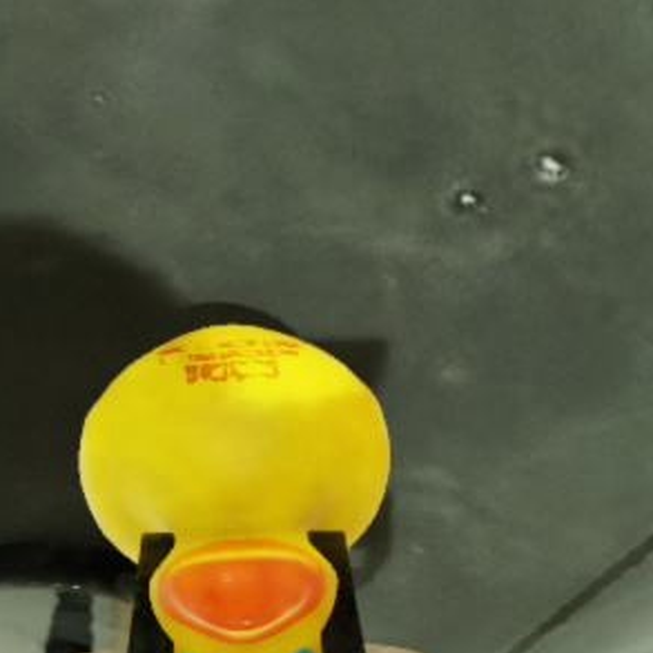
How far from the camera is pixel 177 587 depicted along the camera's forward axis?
9.6 cm

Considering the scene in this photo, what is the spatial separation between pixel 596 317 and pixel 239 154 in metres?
0.11

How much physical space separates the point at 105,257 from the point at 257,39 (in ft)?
0.22

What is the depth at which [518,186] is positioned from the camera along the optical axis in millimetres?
174

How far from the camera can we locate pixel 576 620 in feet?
0.99

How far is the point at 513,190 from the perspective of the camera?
0.17 meters

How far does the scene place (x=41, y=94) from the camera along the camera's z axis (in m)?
0.14

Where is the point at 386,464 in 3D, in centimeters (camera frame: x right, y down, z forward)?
(1.2, 2.6, 13.9)

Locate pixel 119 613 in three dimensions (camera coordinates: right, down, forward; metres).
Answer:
(-0.079, 0.110, 0.258)

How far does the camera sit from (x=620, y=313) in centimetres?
20.5

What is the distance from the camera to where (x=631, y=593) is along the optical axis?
0.944ft

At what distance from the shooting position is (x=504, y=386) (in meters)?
0.22

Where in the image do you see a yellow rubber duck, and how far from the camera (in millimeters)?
(250, 417), 117 millimeters
